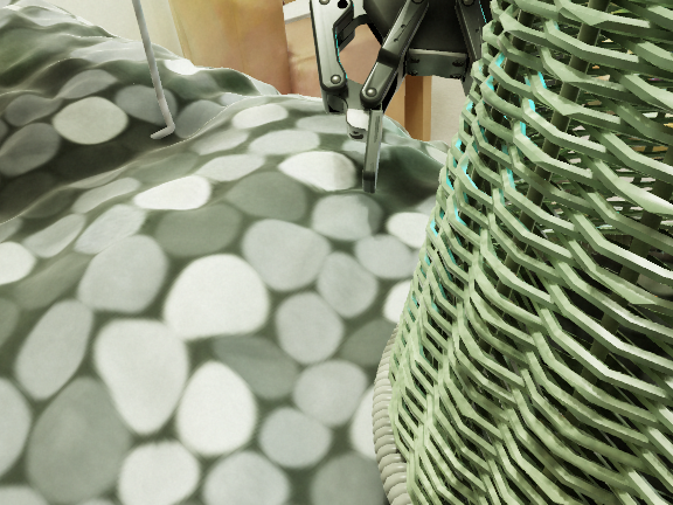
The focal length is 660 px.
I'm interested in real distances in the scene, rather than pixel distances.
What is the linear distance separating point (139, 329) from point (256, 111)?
0.234m

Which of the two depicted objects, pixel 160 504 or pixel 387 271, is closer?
pixel 160 504

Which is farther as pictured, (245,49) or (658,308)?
(245,49)

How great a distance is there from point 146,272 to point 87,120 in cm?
24.3

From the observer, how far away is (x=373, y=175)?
1.056 feet

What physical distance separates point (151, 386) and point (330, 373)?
0.074 meters

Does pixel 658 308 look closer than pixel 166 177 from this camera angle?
Yes

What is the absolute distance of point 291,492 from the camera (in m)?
0.241

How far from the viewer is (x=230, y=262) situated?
310 millimetres

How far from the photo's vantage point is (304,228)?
1.120 feet

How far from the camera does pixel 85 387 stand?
0.868 feet

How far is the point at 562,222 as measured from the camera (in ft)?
0.434

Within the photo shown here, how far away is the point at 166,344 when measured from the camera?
280 mm

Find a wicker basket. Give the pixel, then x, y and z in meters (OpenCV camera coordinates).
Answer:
(443, 320), at (0.029, 0.018, 0.180)

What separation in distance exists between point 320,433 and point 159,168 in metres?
0.226

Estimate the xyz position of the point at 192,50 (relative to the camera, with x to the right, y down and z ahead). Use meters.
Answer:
(-0.399, -0.557, 1.824)

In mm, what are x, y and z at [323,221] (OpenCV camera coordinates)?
(-7, -16, 348)

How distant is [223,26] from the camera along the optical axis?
1.533 meters
